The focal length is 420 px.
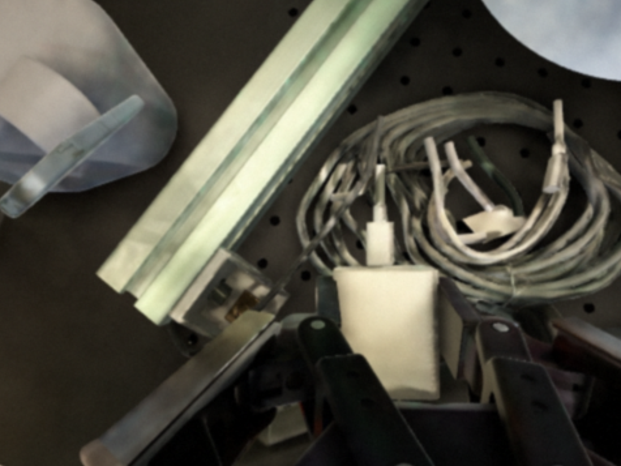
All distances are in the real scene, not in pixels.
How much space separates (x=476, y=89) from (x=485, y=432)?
21.2 cm

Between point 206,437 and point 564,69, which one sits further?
point 564,69

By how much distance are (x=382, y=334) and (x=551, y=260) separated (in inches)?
4.46

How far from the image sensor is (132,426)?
77mm

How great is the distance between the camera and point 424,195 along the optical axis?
23.3 cm

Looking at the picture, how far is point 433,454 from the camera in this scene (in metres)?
0.080

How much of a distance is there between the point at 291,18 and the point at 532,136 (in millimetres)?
158

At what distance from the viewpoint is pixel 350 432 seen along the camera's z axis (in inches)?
3.06

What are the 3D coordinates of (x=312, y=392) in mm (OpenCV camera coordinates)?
(0, 46, 121)

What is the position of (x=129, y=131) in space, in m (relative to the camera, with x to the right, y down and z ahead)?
(-0.087, -0.049, 0.197)

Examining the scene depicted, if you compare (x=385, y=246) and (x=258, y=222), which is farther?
(x=258, y=222)

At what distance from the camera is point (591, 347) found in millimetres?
108

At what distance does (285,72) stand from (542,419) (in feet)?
0.585

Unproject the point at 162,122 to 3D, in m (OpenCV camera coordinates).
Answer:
(-0.079, -0.059, 0.220)

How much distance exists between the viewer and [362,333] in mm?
155

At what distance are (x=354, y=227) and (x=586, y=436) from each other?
0.139m

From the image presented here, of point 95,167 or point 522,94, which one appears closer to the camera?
point 95,167

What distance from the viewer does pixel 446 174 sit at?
8.91 inches

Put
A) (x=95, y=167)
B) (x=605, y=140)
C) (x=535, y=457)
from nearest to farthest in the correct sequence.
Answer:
(x=535, y=457) → (x=95, y=167) → (x=605, y=140)

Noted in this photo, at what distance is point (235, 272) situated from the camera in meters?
0.226

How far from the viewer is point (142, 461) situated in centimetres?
7.3

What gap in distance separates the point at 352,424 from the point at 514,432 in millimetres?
30

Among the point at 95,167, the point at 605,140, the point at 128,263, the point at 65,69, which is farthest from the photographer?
the point at 605,140
